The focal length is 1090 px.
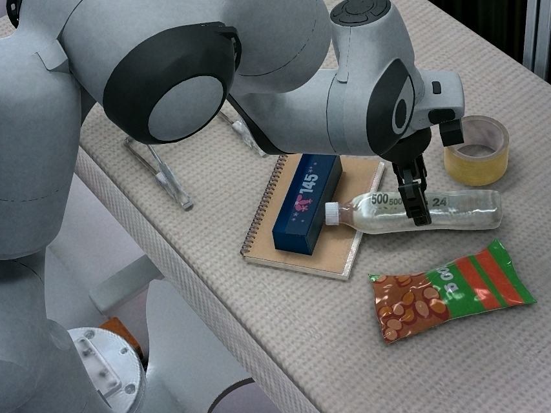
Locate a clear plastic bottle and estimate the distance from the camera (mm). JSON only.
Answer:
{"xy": [482, 214], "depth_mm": 1441}

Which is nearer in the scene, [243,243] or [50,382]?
[50,382]

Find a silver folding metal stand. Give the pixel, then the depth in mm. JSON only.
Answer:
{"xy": [173, 188], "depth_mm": 1556}

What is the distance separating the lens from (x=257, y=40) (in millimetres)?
917

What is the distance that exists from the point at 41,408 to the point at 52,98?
410 mm

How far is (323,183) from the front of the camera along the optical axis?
4.889ft

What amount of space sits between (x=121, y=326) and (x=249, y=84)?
4.408 feet

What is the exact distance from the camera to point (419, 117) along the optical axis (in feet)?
4.210

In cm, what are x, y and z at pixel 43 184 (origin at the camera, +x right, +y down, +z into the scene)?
(-18.8, -1.8, 88.8)

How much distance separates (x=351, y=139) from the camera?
3.861 ft

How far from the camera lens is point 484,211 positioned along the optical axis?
1.441 m

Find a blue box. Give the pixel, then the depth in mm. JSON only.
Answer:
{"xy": [293, 232], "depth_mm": 1442}

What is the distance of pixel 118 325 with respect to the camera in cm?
226.9

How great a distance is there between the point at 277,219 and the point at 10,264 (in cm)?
50.7

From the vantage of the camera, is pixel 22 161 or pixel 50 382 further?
pixel 50 382

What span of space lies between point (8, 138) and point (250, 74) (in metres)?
0.232

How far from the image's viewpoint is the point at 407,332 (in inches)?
54.02

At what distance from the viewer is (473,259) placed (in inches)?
55.49

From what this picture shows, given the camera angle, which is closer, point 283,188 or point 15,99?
point 15,99

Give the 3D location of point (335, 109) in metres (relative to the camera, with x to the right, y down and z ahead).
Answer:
(0.065, -0.105, 1.172)
